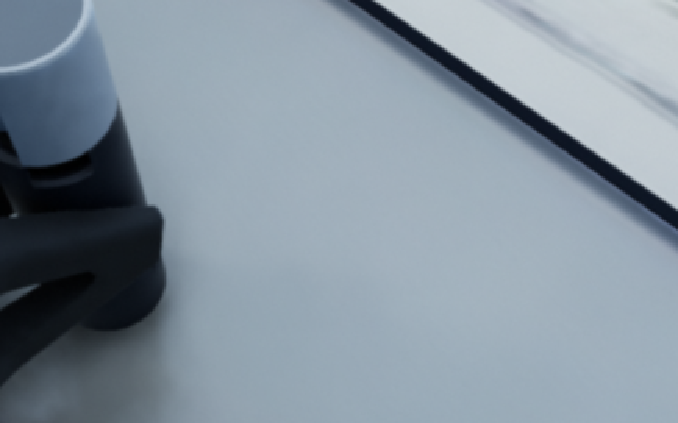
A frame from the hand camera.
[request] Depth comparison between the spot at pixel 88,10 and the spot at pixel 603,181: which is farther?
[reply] The spot at pixel 603,181
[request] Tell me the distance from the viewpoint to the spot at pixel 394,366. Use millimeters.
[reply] 210 millimetres
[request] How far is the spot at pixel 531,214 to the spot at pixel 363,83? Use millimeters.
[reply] 52 millimetres
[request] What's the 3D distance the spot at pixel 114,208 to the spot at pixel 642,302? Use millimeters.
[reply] 113 millimetres
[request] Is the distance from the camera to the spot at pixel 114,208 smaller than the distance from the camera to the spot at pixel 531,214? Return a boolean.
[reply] True
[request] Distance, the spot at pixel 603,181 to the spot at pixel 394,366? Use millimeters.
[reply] 67 millimetres
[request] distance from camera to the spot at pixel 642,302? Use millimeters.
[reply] 220 millimetres
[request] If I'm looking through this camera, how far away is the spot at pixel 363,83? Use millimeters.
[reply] 249 millimetres
